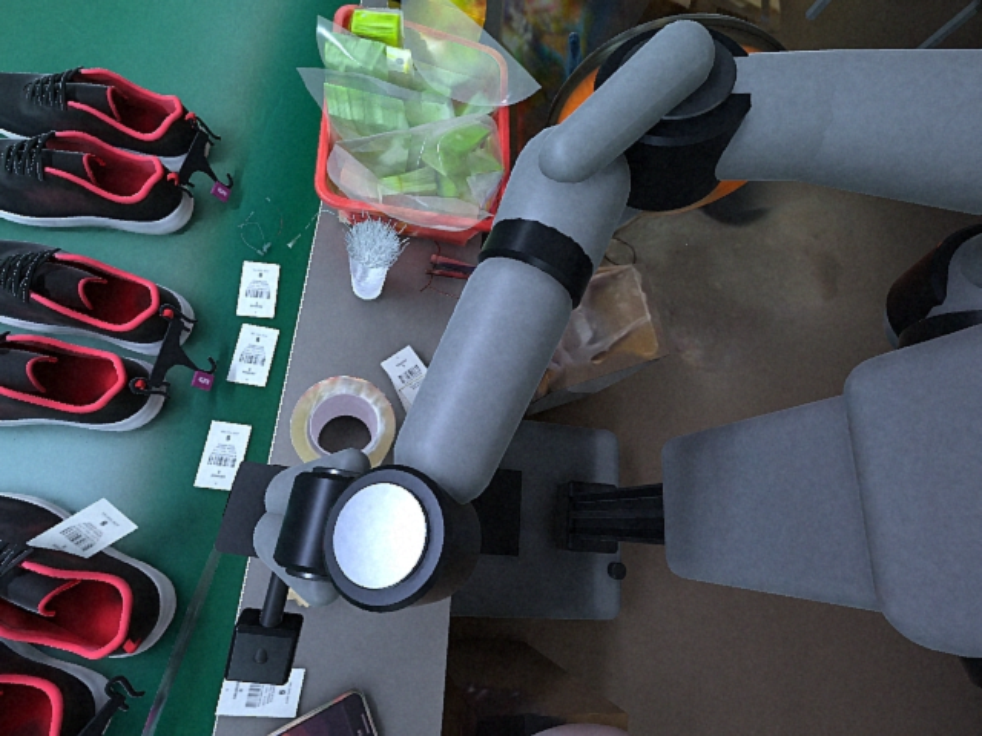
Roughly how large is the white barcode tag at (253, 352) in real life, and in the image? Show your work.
Physical size ≈ 7.8 cm
Edges: (245, 383), (260, 326)
Apparent size = √((260 − 245)² + (383 − 326)²) = 59 px
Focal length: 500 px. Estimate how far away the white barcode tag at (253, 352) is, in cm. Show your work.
Depth = focal length × physical size ÷ apparent size = 500 × 7.8 ÷ 59 = 66.1 cm
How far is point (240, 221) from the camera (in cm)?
70.1
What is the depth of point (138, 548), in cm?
56.2
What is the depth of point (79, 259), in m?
0.551
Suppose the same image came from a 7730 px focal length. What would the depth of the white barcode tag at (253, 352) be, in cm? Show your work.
Depth = focal length × physical size ÷ apparent size = 7730 × 7.8 ÷ 59 = 1021.9 cm
